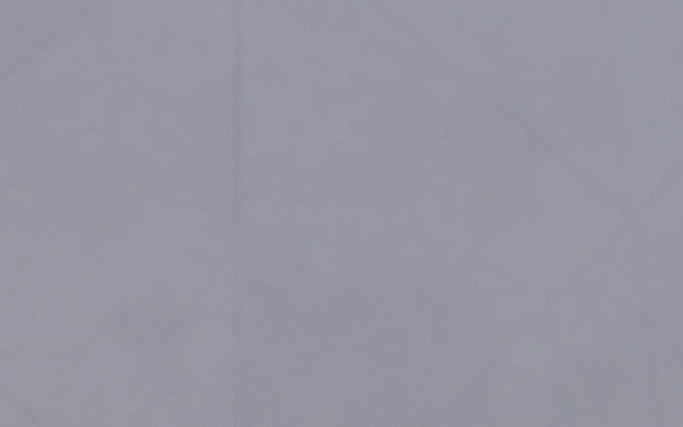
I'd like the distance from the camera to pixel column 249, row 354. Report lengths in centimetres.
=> Approximately 16.1 centimetres
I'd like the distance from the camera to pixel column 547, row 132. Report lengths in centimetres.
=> Approximately 17.6 centimetres
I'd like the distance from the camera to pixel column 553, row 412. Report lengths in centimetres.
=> Approximately 16.2 centimetres
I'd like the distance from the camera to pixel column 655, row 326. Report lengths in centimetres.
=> Approximately 16.7 centimetres
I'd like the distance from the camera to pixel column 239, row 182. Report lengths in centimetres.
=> Approximately 17.0 centimetres
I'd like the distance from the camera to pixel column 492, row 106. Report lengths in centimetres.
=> Approximately 17.7 centimetres
